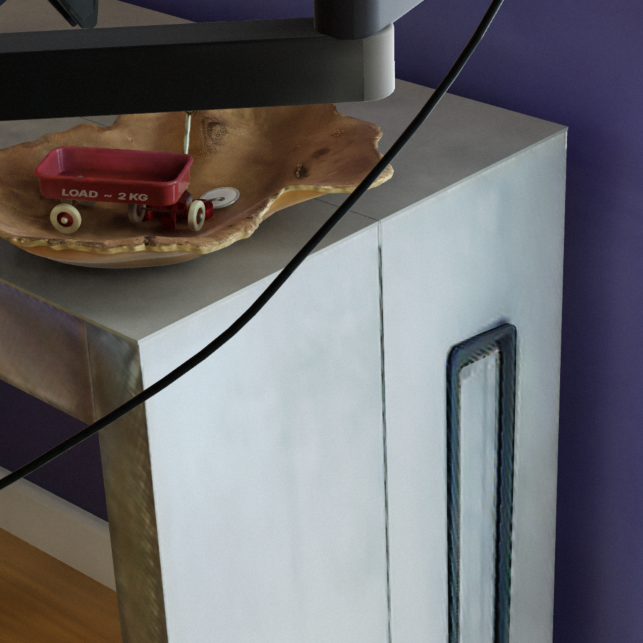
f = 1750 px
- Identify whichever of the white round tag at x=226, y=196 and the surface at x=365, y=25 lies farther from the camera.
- the white round tag at x=226, y=196
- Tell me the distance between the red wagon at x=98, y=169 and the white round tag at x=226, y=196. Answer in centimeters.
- approximately 9.0 cm
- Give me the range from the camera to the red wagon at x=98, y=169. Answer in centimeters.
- approximately 119.7 cm
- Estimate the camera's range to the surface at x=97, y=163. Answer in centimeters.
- approximately 119.6 cm
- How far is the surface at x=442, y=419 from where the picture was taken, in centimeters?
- approximately 133.8 cm
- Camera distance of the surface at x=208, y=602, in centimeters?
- approximately 119.1 cm
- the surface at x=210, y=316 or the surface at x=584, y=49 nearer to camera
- the surface at x=210, y=316
